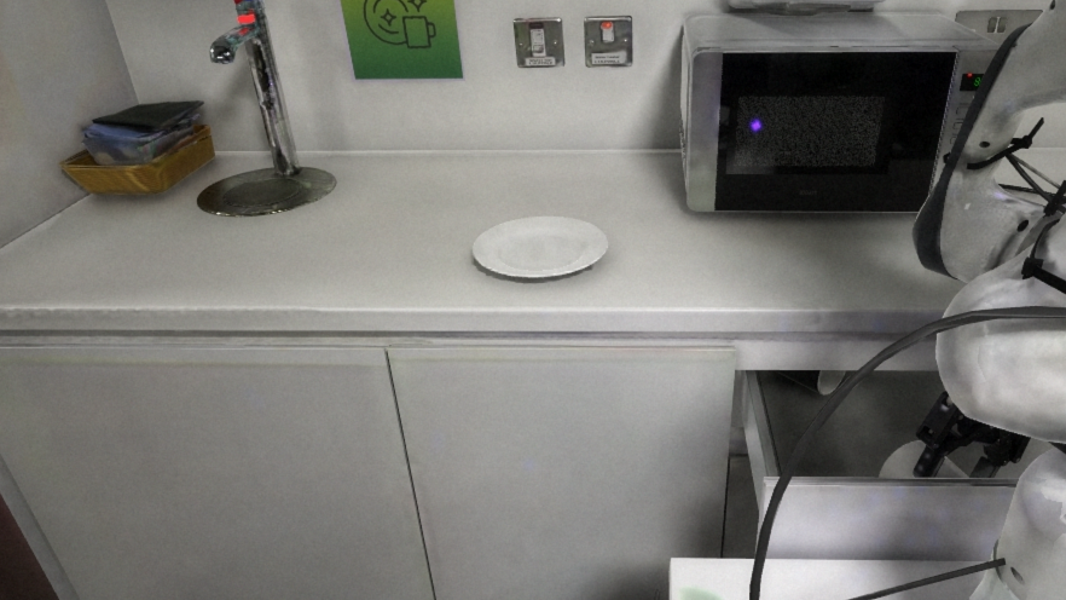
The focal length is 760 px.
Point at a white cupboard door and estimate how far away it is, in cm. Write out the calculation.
Position in the image: (264, 465)
Edges: (32, 512), (418, 512)
Size in the image = 418 - 32 = 386 px
True size ≈ 58.9 cm
Distance = focal length × true size / size in the image = 760 × 58.9 / 386 = 116.0 cm
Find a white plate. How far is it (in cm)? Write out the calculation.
Position in the image: (560, 241)
Edges: (472, 246), (607, 246)
Size in the image = 607 - 472 = 135 px
True size ≈ 18.8 cm
Distance = focal length × true size / size in the image = 760 × 18.8 / 135 = 105.8 cm
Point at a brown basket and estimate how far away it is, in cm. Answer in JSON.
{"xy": [121, 178], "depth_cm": 121.9}
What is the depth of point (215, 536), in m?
1.167
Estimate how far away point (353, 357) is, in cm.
99.2
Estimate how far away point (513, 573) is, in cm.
119.1
